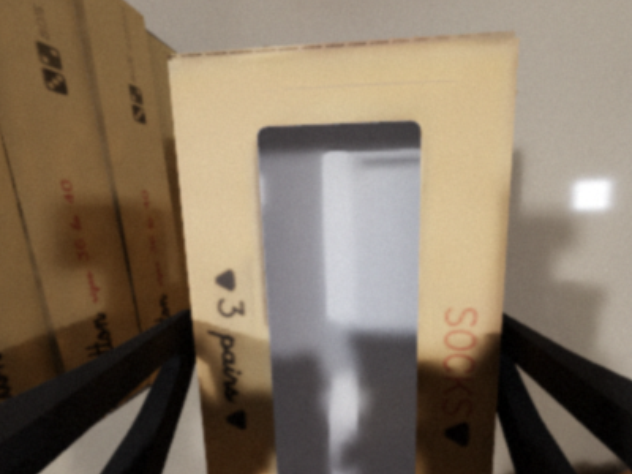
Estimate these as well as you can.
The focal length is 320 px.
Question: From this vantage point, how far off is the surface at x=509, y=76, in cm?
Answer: About 8.0 cm from the camera.

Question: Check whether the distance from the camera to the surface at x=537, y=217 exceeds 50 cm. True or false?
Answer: False

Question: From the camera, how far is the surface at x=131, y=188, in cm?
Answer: About 15.7 cm.

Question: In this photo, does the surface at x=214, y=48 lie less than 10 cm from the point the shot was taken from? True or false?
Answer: False

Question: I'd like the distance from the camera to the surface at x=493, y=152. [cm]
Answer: Its depth is about 8.2 cm.

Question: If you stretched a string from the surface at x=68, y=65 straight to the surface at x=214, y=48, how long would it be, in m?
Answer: Around 0.128 m.

